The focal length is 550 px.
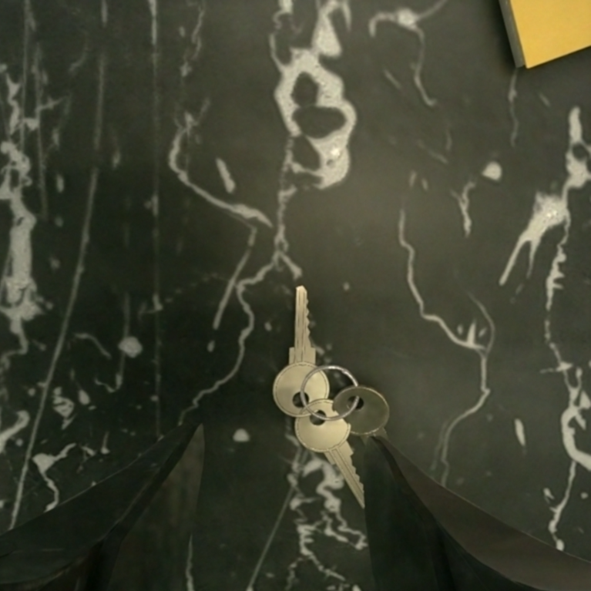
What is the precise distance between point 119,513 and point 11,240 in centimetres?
12.2

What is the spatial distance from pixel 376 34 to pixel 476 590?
16.3cm

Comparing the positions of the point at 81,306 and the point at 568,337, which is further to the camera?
the point at 568,337

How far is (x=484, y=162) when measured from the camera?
0.189m

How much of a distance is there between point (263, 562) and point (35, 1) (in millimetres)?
200

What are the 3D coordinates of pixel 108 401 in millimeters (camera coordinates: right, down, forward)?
(-63, 35, 186)

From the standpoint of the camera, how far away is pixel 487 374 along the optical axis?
200 millimetres

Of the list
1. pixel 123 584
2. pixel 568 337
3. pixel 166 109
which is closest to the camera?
pixel 123 584

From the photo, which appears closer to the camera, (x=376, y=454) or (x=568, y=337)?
(x=376, y=454)

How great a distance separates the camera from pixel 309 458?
197 millimetres

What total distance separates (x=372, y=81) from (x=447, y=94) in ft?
0.084

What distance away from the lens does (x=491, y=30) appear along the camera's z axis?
0.600ft

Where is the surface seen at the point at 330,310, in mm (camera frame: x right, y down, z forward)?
(12, 5, 190)

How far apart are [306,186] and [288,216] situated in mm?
11

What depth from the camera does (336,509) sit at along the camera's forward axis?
0.657ft

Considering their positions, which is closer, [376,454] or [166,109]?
[376,454]

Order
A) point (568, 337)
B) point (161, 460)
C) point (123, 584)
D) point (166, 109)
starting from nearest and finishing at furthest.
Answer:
1. point (123, 584)
2. point (161, 460)
3. point (166, 109)
4. point (568, 337)

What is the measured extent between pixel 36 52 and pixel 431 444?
0.606ft

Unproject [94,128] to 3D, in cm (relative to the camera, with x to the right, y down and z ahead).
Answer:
(-6.3, -5.3, 17.4)

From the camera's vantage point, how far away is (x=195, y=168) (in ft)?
0.586

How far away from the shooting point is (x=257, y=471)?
19.5 cm

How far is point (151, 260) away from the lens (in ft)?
0.594

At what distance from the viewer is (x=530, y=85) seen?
0.613 ft
